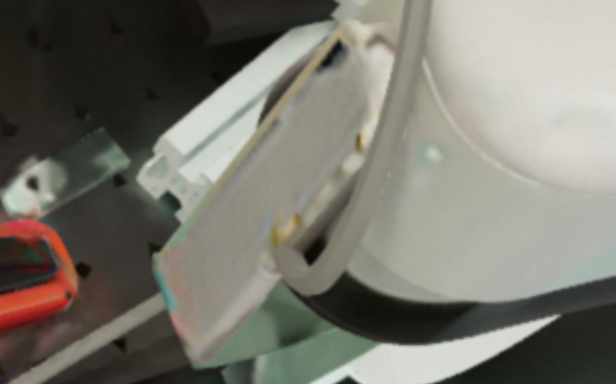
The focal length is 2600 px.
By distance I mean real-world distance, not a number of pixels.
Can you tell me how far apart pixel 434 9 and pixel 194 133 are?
7.24 inches

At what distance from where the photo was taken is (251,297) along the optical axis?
657 mm

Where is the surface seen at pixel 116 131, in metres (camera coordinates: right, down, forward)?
(-0.058, -0.018, 0.787)

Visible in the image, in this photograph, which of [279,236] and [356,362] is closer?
[279,236]

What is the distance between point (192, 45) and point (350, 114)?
0.218m

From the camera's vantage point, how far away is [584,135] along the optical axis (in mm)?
583

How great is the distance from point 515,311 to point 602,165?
0.262 ft

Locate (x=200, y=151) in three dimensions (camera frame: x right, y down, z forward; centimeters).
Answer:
(-3.2, -1.2, 77.1)

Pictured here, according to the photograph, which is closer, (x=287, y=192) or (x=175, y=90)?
(x=287, y=192)

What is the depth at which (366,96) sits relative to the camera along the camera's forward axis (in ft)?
1.968

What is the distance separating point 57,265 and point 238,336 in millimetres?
68

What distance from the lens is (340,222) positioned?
603 mm

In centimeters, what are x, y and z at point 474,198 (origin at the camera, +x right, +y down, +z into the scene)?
(3.8, 0.1, 59.7)

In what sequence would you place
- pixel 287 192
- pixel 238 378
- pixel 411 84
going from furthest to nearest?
pixel 238 378, pixel 287 192, pixel 411 84

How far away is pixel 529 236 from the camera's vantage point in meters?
0.604

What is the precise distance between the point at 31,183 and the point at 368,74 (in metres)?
0.189

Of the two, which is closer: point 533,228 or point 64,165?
point 533,228

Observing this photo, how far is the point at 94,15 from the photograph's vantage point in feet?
2.653

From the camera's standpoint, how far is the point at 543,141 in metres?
0.583

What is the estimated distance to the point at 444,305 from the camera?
2.094 feet

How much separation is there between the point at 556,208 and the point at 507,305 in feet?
0.195

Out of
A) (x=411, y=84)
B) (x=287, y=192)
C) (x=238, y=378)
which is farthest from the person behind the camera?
(x=238, y=378)

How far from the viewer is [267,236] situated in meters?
0.644
